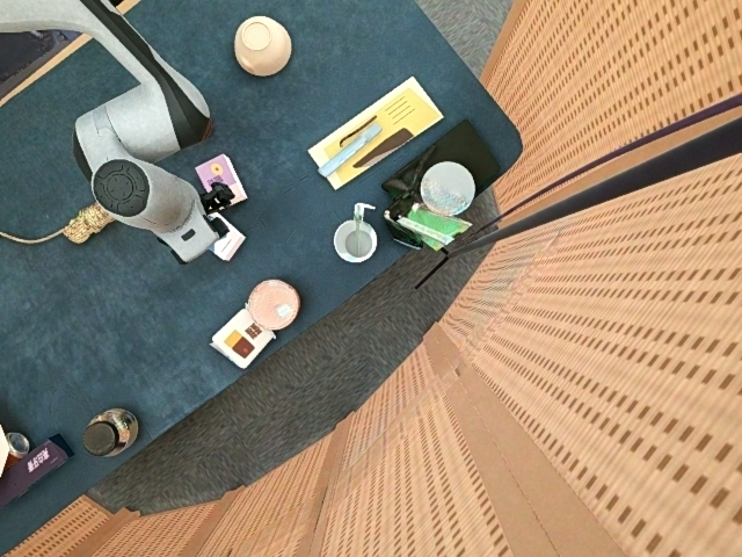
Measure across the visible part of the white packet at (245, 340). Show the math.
Actual span: about 8.6 cm
Edge pixels: (227, 322), (258, 353)
Span in the image = sqrt((258 - 227)^2 + (353 - 322)^2) = 44 px
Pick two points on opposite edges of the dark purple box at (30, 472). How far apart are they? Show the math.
Actual span: about 5.5 cm
Edge pixels: (20, 459), (38, 481)
Span in the image = sqrt((38 - 20)^2 + (481 - 459)^2) = 28 px
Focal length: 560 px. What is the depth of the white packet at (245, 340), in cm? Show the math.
Distance = focal length * actual span / span in the image = 560 * 8.6 / 44 = 109.5 cm
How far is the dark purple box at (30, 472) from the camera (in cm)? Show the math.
Distance = focal length * actual span / span in the image = 560 * 5.5 / 28 = 110.0 cm
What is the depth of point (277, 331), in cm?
111.8
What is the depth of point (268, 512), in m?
1.36
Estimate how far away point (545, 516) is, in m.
0.42
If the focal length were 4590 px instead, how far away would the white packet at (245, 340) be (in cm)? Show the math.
Distance = focal length * actual span / span in the image = 4590 * 8.6 / 44 = 897.1 cm
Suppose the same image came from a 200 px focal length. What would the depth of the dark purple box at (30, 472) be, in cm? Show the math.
Distance = focal length * actual span / span in the image = 200 * 5.5 / 28 = 39.3 cm
